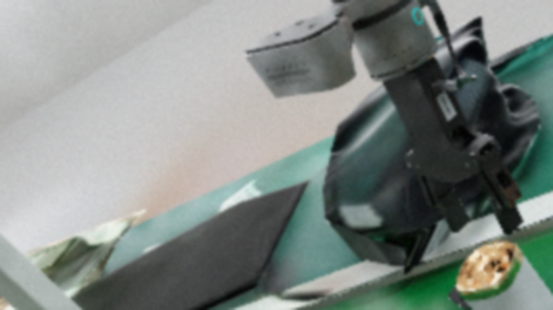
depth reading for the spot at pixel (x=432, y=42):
753 millimetres.
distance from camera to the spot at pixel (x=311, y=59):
673 millimetres.
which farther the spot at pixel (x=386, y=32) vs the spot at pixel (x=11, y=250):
The spot at pixel (x=11, y=250).
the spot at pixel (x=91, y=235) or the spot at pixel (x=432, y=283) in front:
The spot at pixel (x=432, y=283).
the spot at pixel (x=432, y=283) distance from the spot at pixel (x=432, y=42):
256 millimetres.
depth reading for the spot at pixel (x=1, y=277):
1135 millimetres.
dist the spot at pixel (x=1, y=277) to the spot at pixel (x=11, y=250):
31 millimetres.
